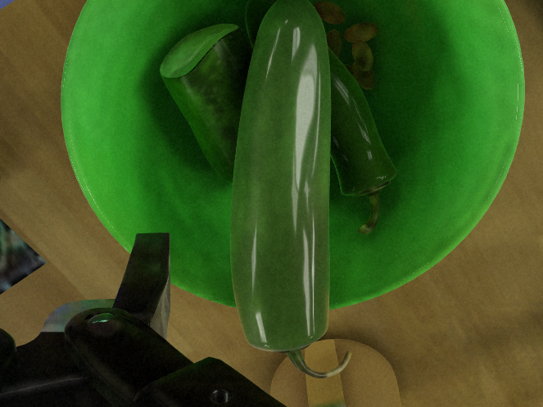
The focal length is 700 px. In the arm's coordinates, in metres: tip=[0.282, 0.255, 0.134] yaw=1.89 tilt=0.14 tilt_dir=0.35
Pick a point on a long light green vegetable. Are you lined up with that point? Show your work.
Long light green vegetable: pixel (265, 291)
Where the gripper would land: (322, 114)
Error right in the image ≈ -0.018 m
Error up in the image ≈ -0.054 m
Image right, in the arm's axes = (cos(yaw), sin(yaw)) = (cos(1.89), sin(1.89)) = (-0.314, 0.949)
Image up, in the arm's axes = (-sin(yaw), cos(yaw)) = (-0.949, -0.314)
Move = error right × image right + error up × image up = -0.018 × (-0.314, 0.949) + (-0.054) × (-0.949, -0.314) = (0.057, 0.000) m
Target = tip + move = (0.282, 0.255) + (0.057, 0.000) = (0.339, 0.255) m
Distance to move = √(0.057² + 0.000²) = 0.057 m
Lined up (within 0.02 m)? 0.057 ≥ 0.02, so no
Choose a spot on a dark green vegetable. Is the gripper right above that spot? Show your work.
Dark green vegetable: pixel (359, 171)
Where the gripper would land: (322, 114)
Error right in the image ≈ 0.020 m
Error up in the image ≈ -0.031 m
Image right, in the arm's axes = (cos(yaw), sin(yaw)) = (cos(1.89), sin(1.89)) = (-0.314, 0.949)
Image up, in the arm's axes = (-sin(yaw), cos(yaw)) = (-0.949, -0.314)
Move = error right × image right + error up × image up = 0.020 × (-0.314, 0.949) + (-0.031) × (-0.949, -0.314) = (0.023, 0.029) m
Target = tip + move = (0.282, 0.255) + (0.023, 0.029) = (0.305, 0.284) m
Distance to move = √(0.023² + 0.029²) = 0.037 m
Lined up (within 0.02 m)? 0.037 ≥ 0.02, so no
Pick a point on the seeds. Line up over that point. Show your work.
Seeds: pixel (358, 69)
Where the gripper would land: (322, 114)
Error right in the image ≈ 0.021 m
Error up in the image ≈ -0.004 m
Image right, in the arm's axes = (cos(yaw), sin(yaw)) = (cos(1.89), sin(1.89)) = (-0.314, 0.949)
Image up, in the arm's axes = (-sin(yaw), cos(yaw)) = (-0.949, -0.314)
Move = error right × image right + error up × image up = 0.021 × (-0.314, 0.949) + (-0.004) × (-0.949, -0.314) = (-0.003, 0.021) m
Target = tip + move = (0.282, 0.255) + (-0.003, 0.021) = (0.279, 0.276) m
Distance to move = √((-0.003)² + 0.021²) = 0.021 m
Lined up already (within 0.02 m)? 0.021 ≥ 0.02, so no
